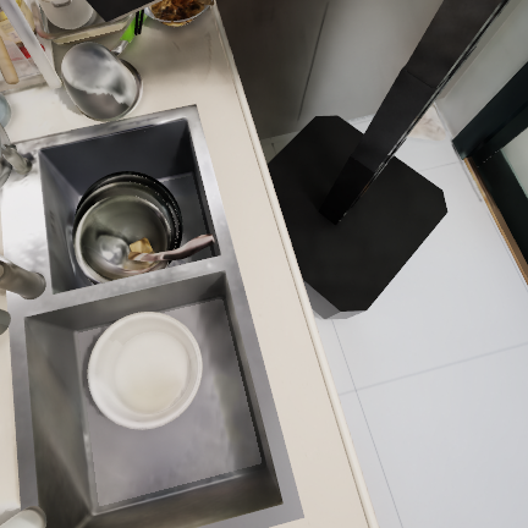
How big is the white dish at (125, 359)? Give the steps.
Actual span ≈ 22.5 cm
Edges: (102, 412), (186, 328)
Apparent span = √((186 - 102)² + (412 - 328)²) = 119 px
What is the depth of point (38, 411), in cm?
59.0
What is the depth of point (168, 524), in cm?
55.5
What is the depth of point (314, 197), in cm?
128.8
